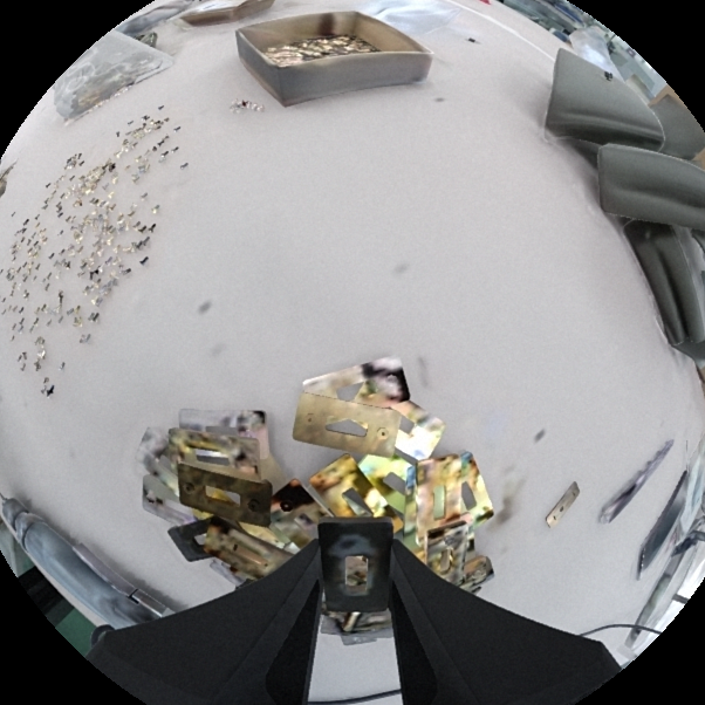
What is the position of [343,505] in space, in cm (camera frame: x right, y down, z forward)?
(-0.4, 6.9, 11.6)

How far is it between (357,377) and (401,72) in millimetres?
245

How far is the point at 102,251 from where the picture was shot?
0.393 ft

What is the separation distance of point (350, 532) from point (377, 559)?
0.01m

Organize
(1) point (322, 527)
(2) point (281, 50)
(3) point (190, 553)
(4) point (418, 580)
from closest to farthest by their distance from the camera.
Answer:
(4) point (418, 580), (1) point (322, 527), (3) point (190, 553), (2) point (281, 50)

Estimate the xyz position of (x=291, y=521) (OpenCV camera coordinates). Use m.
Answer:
(-0.027, 0.074, 0.106)

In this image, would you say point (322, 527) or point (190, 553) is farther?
point (190, 553)

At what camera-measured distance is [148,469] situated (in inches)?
4.33

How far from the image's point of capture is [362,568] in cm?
10.6

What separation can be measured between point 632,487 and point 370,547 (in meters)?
0.28

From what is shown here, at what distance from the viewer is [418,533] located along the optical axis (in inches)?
4.47

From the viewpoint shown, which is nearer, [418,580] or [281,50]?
[418,580]

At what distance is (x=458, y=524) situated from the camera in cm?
11.3

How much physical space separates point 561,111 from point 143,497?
17.96 inches

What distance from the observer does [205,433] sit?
0.11 metres

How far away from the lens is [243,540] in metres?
0.10

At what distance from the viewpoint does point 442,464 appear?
4.67 inches
